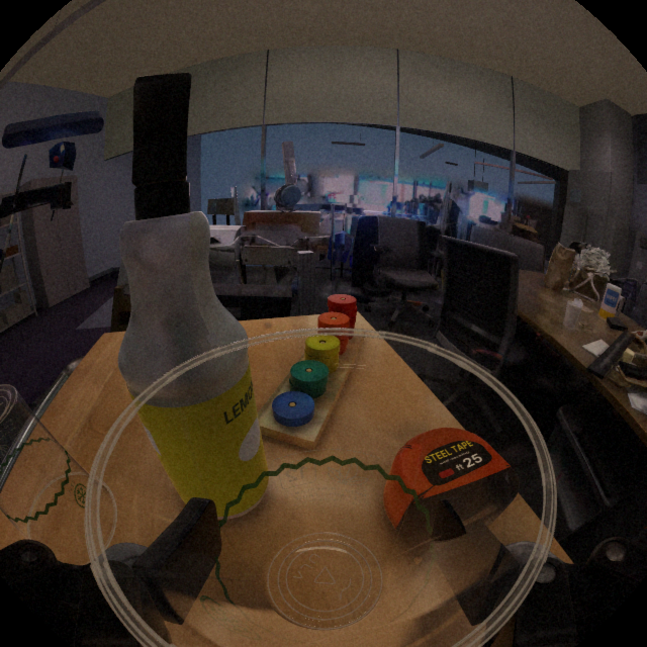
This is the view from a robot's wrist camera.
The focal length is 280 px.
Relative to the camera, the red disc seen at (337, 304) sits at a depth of 34.7 cm.
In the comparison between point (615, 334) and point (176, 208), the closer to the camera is point (176, 208).
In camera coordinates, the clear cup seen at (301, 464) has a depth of 9.9 cm.
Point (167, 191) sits 8.9 cm from the camera.
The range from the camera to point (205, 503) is 6.5 cm.
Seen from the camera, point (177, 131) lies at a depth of 8.0 cm.
